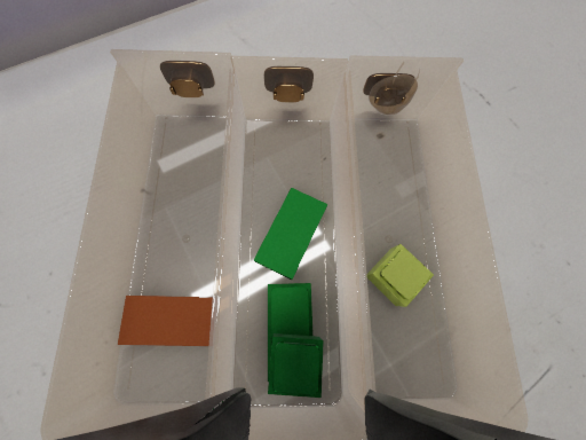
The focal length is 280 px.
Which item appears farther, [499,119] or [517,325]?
[499,119]

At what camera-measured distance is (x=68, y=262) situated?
8.64 inches

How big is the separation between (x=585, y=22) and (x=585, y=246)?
25.7 centimetres

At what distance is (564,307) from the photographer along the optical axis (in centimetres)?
22.3

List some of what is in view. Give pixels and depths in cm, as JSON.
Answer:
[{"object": "brown toy brick", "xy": [149, 328], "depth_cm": 19.3}, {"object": "small yellow green toy brick", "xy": [405, 277], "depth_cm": 19.9}]

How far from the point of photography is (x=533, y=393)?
0.206 m

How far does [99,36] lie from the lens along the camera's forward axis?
0.281 metres

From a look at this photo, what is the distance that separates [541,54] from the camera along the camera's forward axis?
29.3 centimetres

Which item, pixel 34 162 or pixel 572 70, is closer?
pixel 34 162

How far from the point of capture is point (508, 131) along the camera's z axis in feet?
0.874

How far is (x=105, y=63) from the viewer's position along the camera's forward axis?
0.271 meters

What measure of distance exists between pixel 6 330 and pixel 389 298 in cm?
28.0

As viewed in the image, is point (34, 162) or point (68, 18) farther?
point (68, 18)

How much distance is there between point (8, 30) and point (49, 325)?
259 mm

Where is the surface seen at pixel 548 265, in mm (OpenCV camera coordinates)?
(209, 37, 232)

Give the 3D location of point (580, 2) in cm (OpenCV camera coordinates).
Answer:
(31.9, -24.1, 31.6)

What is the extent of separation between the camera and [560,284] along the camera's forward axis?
22.8 cm

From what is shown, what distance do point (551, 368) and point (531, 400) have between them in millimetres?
29
